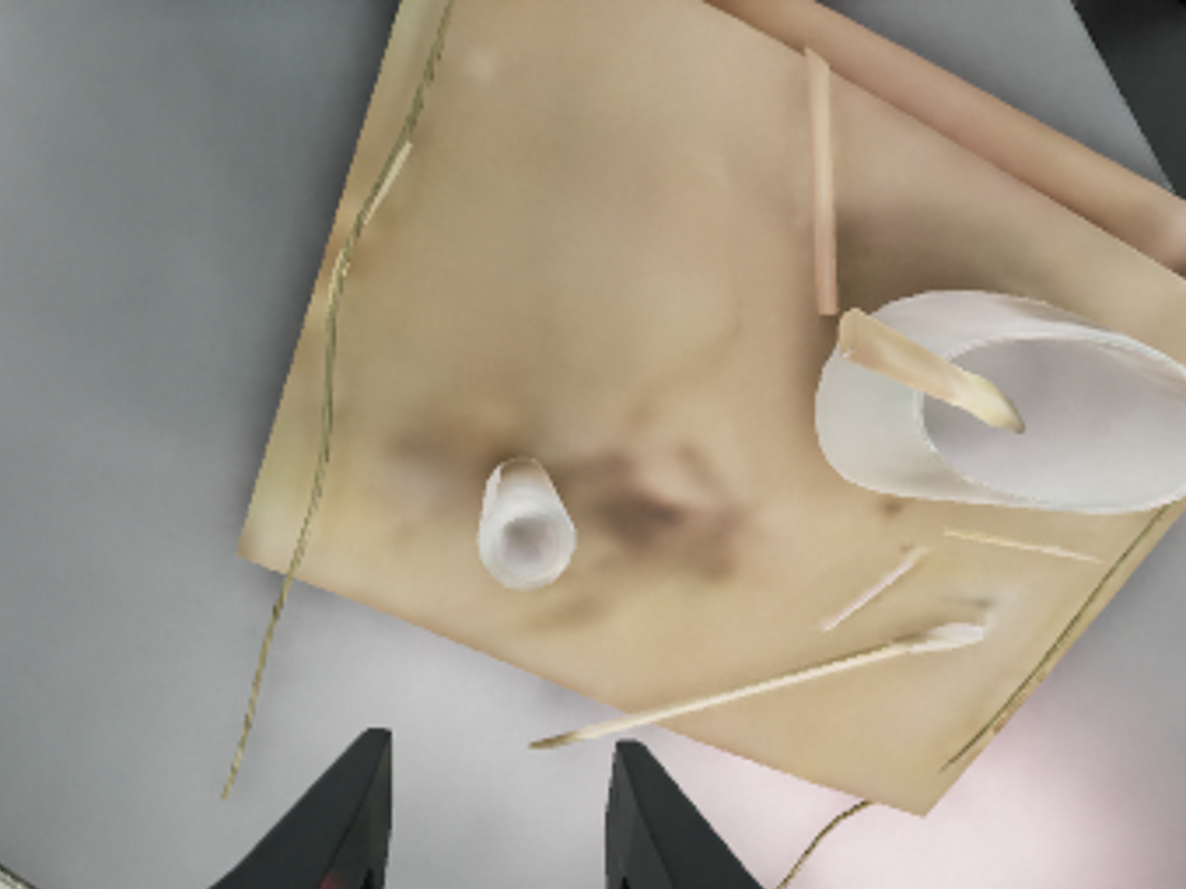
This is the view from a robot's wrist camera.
Given the wooden stick seen at <872, 344> and the thin stick seen at <820, 96>, return the one closer to the camera. The wooden stick.
Give the 3D distance separating the wooden stick seen at <872, 344> and the long thin rod seen at <932, 642>. Roughly is fine. Write numbers in words. Twelve centimetres.
Along the viewing direction, how far away is the short white hollow cylinder? Roughly is fine. Write numbers in words. Fourteen centimetres.
